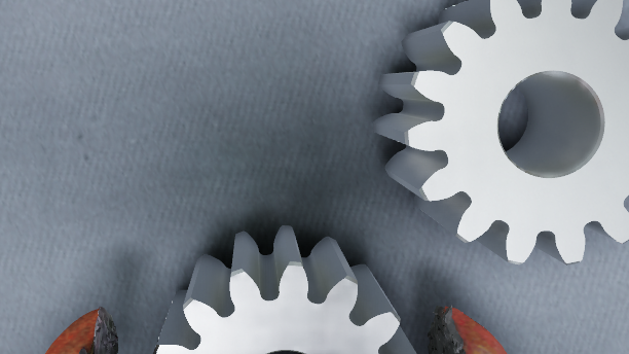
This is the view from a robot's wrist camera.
left/right shift for the silver gear at 571,130 (m): 0.046 to the right
left/right shift for pixel 600,133 (m): 0.046 to the right
left/right shift for pixel 537,12 (m): 0.037 to the right
